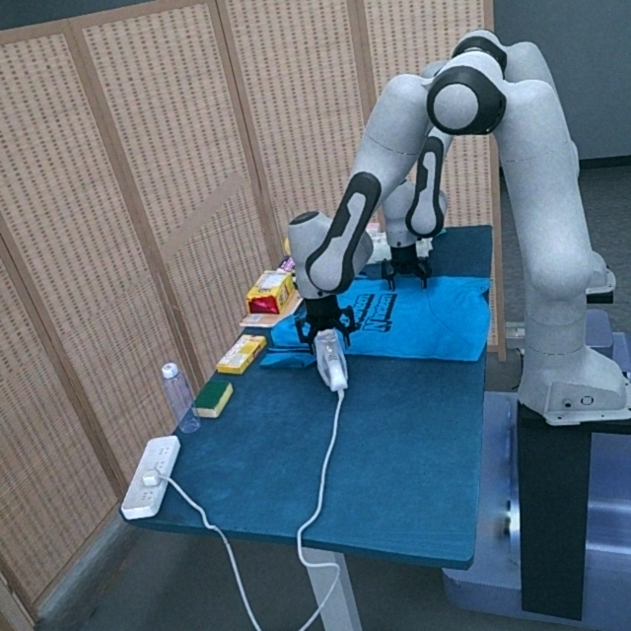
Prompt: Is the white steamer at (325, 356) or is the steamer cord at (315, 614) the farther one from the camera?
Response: white steamer

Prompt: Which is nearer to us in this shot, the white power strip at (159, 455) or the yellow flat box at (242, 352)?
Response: white power strip

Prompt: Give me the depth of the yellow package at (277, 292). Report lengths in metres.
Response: 1.75

